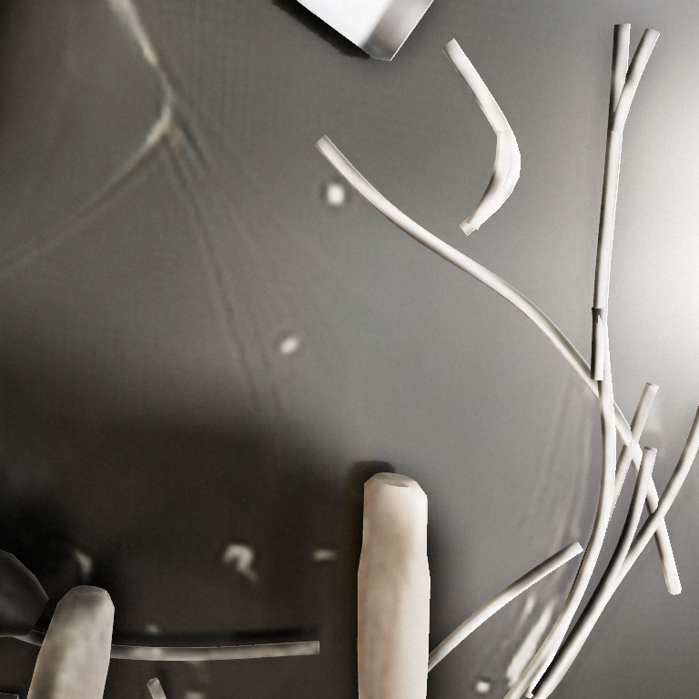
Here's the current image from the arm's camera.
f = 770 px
The range from the camera to the thin forked strand at [622, 81] is 8 cm.
The slim beige stick at [388, 552] sits 9 cm from the camera.
From the viewpoint of this photo, pixel [239, 482] is 9 cm away.
The depth of pixel [682, 293] is 9 cm.
From where the picture was taken, the white strand at [560, 663] is about 10 cm away.
The distance between the lens and pixel [349, 247] is 9 cm.
